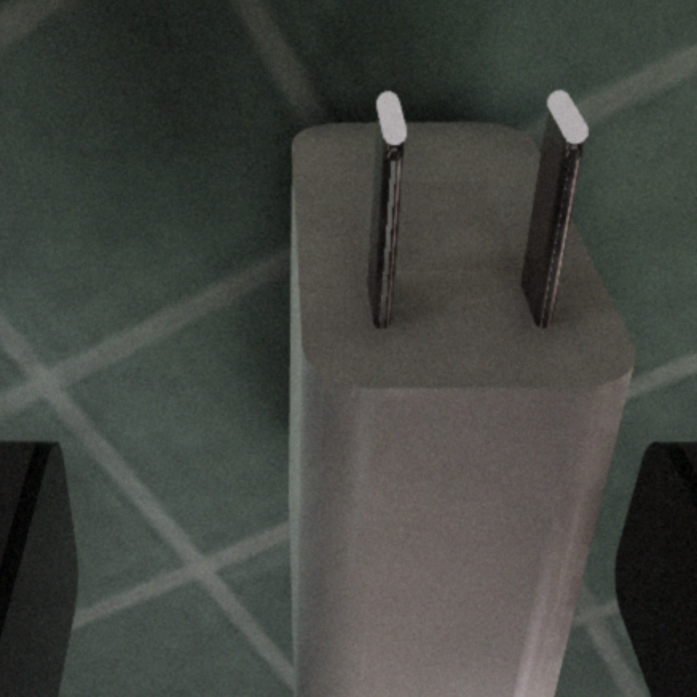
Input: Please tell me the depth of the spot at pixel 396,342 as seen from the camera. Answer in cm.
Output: Around 8.5cm.
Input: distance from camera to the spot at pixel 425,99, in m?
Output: Maybe 0.123m.
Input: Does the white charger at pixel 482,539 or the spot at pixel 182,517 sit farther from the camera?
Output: The farther one is the spot at pixel 182,517.
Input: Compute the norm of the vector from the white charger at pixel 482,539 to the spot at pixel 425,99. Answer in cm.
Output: About 5.5cm, straight-line.
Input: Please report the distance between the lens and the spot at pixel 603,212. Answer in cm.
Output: It's roughly 13.2cm from the lens.
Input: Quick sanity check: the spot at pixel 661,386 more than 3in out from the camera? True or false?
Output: true
